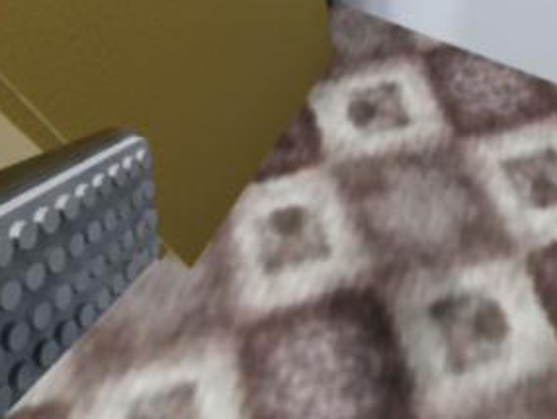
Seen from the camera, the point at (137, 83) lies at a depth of 0.590 m.
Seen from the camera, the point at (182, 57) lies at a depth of 0.629 m.
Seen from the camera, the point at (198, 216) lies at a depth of 0.799 m.
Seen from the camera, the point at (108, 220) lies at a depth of 0.087 m.
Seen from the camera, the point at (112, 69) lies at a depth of 0.554 m.
